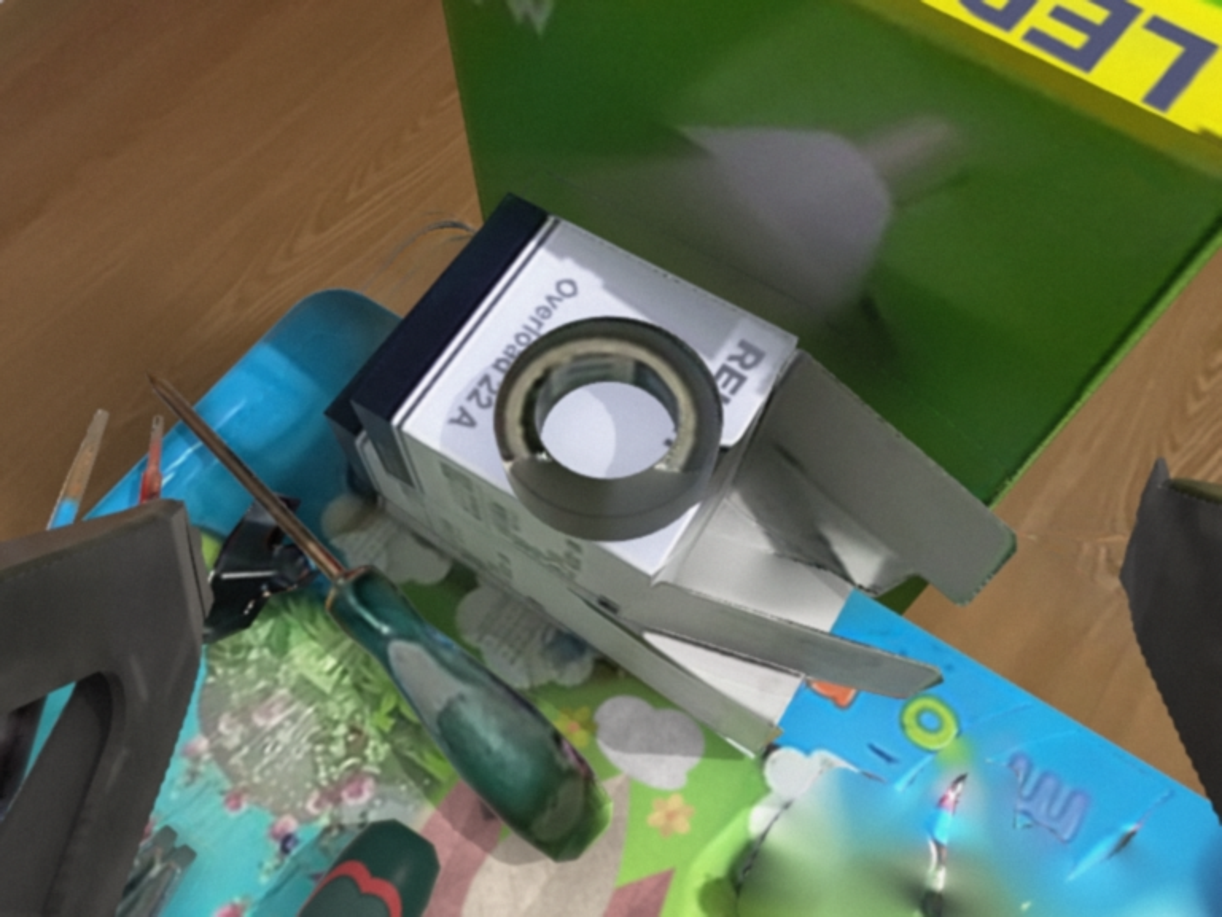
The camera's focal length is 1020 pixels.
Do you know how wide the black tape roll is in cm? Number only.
5.4

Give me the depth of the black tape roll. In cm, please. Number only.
25.1

